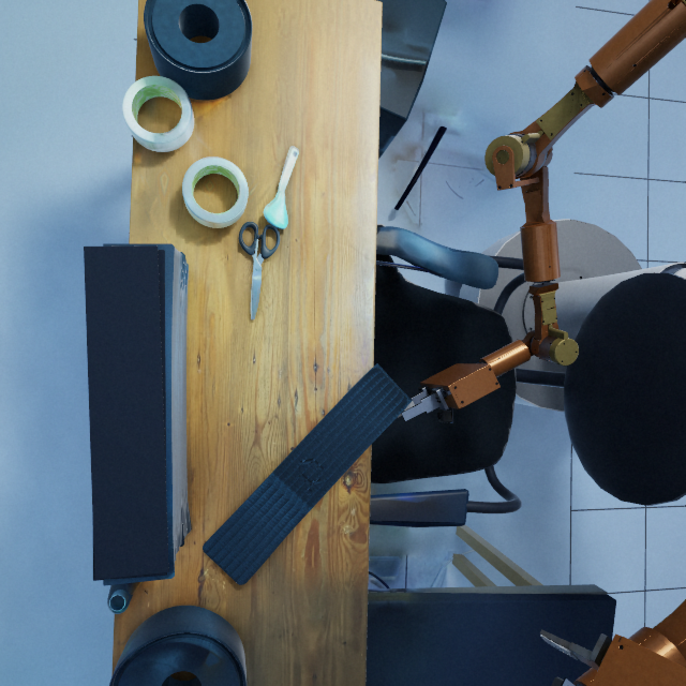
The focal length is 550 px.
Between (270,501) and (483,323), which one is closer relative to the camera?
(270,501)

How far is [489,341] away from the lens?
1.282 metres

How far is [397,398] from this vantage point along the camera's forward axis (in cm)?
97.6

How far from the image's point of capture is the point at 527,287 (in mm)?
1508

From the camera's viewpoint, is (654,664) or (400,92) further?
(400,92)

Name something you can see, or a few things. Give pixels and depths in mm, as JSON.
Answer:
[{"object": "white roll", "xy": [135, 94], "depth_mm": 858}, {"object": "dark rectangular block", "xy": [125, 423], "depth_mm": 713}, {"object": "utensil", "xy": [276, 217], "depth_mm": 918}, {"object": "dark strip", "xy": [348, 433], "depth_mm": 955}, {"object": "black handled scissors", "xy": [256, 284], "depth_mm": 927}]

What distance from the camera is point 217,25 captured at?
867 millimetres

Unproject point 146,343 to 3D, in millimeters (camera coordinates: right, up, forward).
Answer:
(-258, -1, 718)

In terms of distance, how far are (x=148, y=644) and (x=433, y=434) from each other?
2.339 feet

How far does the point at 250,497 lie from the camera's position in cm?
91.7

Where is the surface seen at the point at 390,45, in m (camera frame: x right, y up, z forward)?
(0.124, 0.771, 1.421)

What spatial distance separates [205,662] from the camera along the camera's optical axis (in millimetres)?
824

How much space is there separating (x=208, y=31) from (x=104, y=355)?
1.877 ft

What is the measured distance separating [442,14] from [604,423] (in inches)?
44.08

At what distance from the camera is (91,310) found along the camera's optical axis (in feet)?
2.322

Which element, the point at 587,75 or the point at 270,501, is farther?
the point at 270,501

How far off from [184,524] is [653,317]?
862 mm

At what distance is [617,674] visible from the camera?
1.617ft
